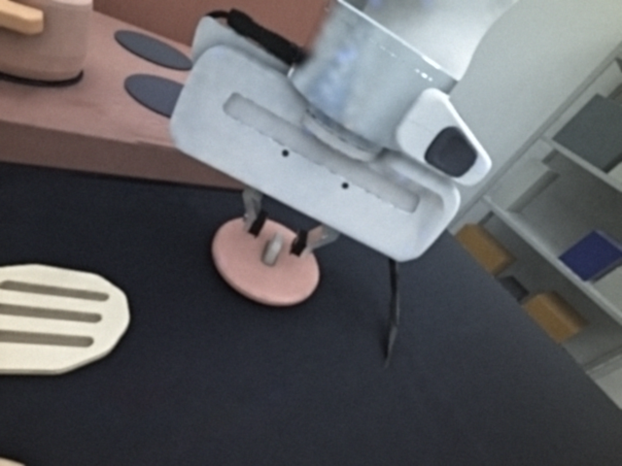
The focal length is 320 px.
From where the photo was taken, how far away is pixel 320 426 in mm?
206

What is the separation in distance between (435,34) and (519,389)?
1.167 ft

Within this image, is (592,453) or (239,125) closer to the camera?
(239,125)

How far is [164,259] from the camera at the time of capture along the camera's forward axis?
0.801ft

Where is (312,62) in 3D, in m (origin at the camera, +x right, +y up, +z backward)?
(0.001, 0.090, -0.168)

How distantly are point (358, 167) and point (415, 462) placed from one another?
206 millimetres

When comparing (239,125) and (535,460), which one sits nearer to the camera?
(239,125)

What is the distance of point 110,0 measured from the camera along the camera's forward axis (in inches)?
17.69

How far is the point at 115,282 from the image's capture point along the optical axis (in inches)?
8.37

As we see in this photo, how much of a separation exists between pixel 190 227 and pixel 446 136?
216 millimetres

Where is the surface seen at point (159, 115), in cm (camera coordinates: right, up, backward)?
(-15.4, 12.0, -32.4)

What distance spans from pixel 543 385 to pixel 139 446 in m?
0.408

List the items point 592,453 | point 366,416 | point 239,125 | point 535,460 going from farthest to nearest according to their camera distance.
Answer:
point 592,453
point 535,460
point 366,416
point 239,125

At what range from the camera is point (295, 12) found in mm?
565

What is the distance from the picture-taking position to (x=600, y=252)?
1.503 m

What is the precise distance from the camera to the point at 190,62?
1.527ft

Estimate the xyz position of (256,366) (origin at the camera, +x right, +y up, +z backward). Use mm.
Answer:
(-37, -91, -216)

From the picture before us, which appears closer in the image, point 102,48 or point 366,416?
point 366,416

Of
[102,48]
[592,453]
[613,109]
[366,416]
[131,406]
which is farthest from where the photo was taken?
[613,109]

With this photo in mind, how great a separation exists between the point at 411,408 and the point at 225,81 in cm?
26.9

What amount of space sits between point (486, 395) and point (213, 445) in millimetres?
259

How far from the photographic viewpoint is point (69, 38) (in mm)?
255

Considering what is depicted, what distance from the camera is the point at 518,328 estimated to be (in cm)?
43.1
